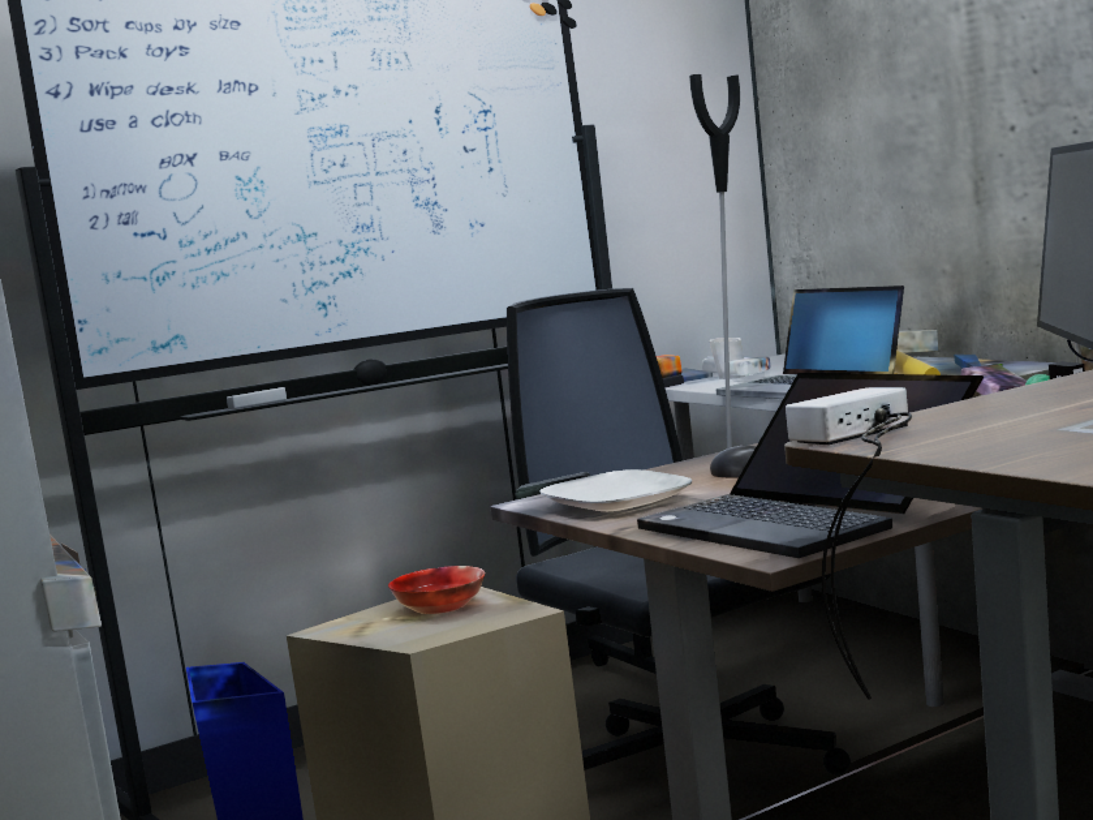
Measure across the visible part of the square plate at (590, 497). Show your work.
Physical span ≈ 23.0 cm
Edges: (552, 500), (691, 480)
Apparent span = √((691 - 552)² + (500 - 480)²) = 140 px
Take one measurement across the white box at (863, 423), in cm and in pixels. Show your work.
Physical span ≈ 15.2 cm
Edges: (786, 423), (908, 423)
Apparent span = 908 - 786 = 122 px
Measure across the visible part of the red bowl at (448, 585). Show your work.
Physical span ≈ 13.2 cm
Edges: (394, 596), (481, 584)
Apparent span = √((481 - 394)² + (596 - 584)²) = 88 px
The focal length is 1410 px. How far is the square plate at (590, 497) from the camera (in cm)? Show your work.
Depth = focal length · physical span / apparent span = 1410 · 23.0 / 140 = 231.6 cm
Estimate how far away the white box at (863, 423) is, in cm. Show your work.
Depth = focal length · physical span / apparent span = 1410 · 15.2 / 122 = 175.7 cm
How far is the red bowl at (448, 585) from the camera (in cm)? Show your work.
Depth = focal length · physical span / apparent span = 1410 · 13.2 / 88 = 211.5 cm
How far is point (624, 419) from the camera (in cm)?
314.4
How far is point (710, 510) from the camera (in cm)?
212.9
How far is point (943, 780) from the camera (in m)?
2.85
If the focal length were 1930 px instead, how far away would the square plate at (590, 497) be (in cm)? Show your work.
Depth = focal length · physical span / apparent span = 1930 · 23.0 / 140 = 317.1 cm
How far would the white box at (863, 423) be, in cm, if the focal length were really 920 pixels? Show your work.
Depth = focal length · physical span / apparent span = 920 · 15.2 / 122 = 114.6 cm
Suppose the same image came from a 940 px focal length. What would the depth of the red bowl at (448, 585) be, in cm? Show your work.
Depth = focal length · physical span / apparent span = 940 · 13.2 / 88 = 141.0 cm
